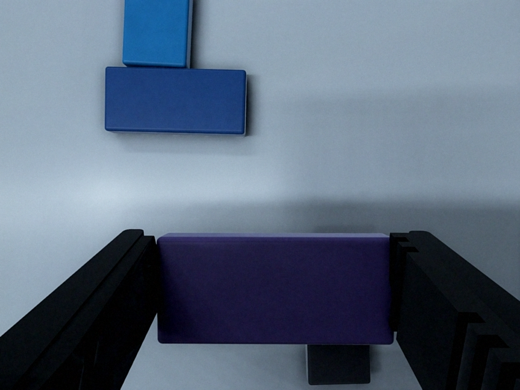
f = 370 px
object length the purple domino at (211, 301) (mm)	42
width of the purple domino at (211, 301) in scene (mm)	20
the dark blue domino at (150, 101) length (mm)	43
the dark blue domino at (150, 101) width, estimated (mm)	20
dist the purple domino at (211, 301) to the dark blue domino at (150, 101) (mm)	70
